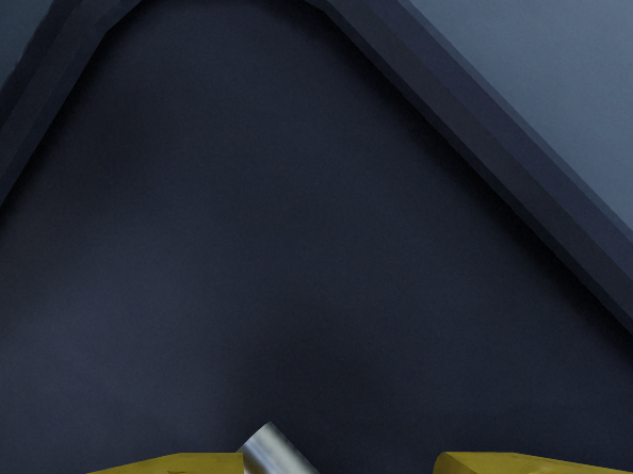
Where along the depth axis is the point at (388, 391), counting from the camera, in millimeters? 110 millimeters
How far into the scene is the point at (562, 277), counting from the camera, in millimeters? 106 millimeters
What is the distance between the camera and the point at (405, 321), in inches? 4.3 inches
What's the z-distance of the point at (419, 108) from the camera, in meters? 0.101 meters
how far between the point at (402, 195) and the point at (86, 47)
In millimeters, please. 37 millimeters
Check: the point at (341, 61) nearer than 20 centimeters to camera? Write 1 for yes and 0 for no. 1
